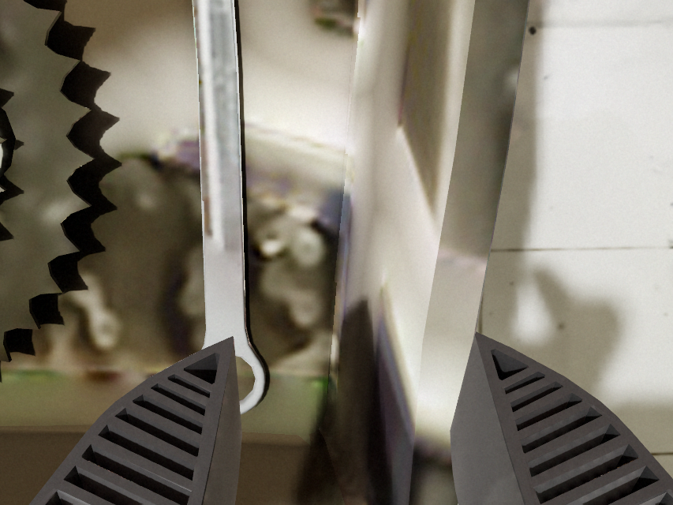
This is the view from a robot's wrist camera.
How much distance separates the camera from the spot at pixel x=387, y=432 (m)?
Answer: 0.164 m
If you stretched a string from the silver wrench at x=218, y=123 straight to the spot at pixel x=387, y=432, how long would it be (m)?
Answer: 0.097 m
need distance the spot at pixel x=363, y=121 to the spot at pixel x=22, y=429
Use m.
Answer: 0.135 m
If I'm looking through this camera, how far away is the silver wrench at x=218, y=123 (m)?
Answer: 0.198 m
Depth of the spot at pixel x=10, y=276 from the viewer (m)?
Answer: 0.189 m
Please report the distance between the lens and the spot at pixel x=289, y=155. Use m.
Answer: 0.205 m
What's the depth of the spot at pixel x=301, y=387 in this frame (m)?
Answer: 0.214 m
